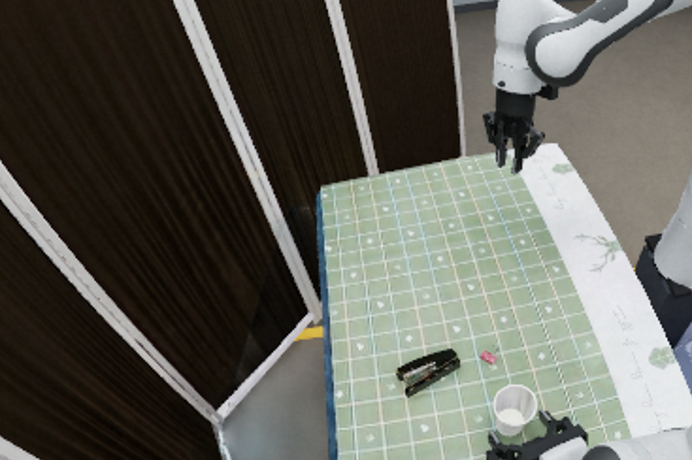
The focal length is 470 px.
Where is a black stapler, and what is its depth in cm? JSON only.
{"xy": [425, 377], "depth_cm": 82.3}
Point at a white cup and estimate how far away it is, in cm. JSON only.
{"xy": [521, 400], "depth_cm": 72.8}
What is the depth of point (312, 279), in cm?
178.0
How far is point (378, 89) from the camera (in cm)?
170.3
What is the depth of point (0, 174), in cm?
82.2
